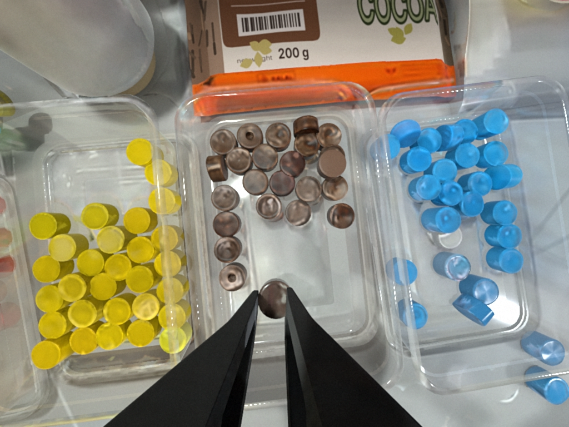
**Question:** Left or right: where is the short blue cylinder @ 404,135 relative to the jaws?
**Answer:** right

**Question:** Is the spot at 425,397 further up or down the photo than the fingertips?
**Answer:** Down.

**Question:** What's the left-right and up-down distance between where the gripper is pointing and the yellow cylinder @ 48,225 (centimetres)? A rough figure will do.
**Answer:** 15 left and 3 up

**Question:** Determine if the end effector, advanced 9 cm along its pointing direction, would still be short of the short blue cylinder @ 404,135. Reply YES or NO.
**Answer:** NO.

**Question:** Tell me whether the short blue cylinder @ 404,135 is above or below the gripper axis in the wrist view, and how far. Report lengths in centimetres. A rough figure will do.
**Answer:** 9 up

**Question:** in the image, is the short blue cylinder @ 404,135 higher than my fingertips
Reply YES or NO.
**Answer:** YES.

